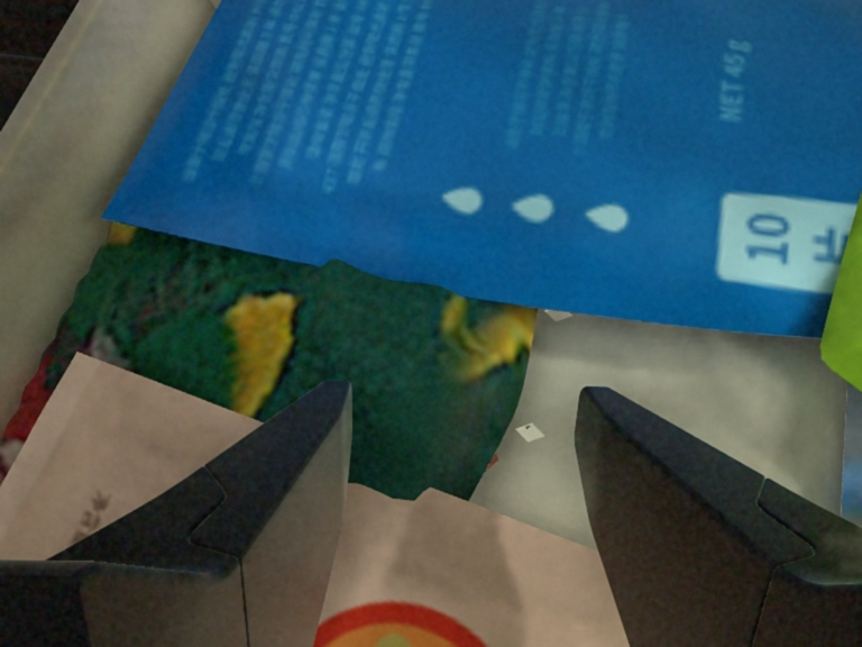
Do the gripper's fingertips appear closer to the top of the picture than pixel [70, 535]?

Yes.

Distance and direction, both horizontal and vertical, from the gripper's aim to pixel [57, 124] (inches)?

3.4 inches left, 1.5 inches up.

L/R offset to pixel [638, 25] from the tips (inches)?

1.7 inches right.

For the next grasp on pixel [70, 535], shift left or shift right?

Left.

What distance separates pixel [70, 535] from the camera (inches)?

Approximately 5.0 inches.

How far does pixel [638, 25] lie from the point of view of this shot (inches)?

Approximately 6.4 inches.

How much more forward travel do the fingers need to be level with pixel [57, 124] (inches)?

Approximately 2.4 inches.

